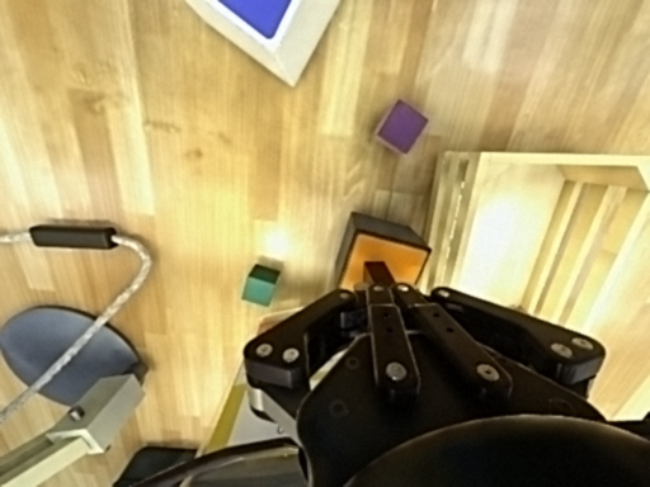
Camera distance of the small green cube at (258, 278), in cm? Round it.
Its depth is about 21 cm.
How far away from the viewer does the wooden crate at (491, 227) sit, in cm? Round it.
About 21 cm.
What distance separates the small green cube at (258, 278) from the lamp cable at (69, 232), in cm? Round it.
I get 16 cm.
